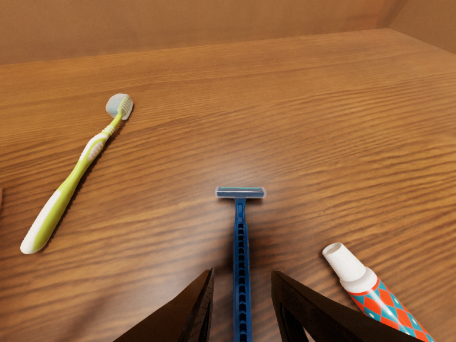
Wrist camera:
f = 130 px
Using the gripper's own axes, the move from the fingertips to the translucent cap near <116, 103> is 149 mm to the left, 150 mm up and 92 mm forward.
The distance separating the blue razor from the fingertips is 38 mm.
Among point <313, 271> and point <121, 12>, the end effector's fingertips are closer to point <313, 271>.
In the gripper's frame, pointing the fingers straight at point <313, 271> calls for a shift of 58 mm to the right and 16 mm down.
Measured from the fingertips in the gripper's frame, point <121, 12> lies 197 mm to the left, 350 mm up and 150 mm forward.
